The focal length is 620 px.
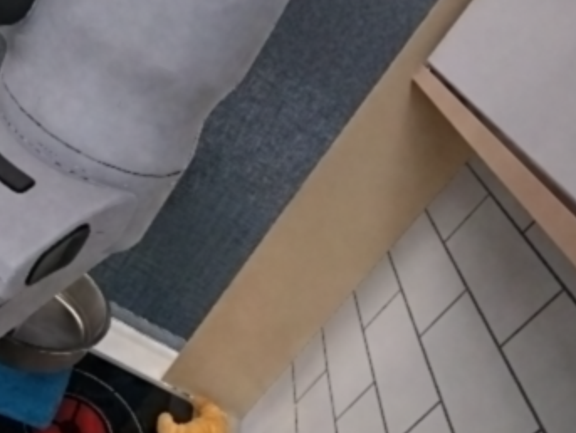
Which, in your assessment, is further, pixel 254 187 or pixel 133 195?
pixel 254 187

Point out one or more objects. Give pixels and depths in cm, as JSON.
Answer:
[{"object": "golden orange croissant", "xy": [204, 432], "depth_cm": 41.6}]

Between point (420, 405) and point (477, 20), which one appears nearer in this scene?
point (420, 405)

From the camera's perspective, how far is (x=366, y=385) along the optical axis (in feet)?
1.177

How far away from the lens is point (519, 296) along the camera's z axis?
292 mm

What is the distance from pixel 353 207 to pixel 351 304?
0.226 ft

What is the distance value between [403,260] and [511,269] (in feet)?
0.329

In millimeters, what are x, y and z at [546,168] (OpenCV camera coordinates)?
(83, -15, 215)

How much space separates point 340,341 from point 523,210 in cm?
14.9

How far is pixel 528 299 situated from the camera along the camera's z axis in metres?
0.286

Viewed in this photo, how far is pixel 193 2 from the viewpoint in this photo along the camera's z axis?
207 millimetres

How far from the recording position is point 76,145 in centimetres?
22.7

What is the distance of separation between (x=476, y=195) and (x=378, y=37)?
9.81 inches

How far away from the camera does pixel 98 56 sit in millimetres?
215

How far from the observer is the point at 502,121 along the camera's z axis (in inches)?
10.11

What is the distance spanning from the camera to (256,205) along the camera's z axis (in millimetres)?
623

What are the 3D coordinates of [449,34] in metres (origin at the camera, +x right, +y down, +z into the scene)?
(0.085, -0.097, 0.360)

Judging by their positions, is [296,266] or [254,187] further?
[254,187]
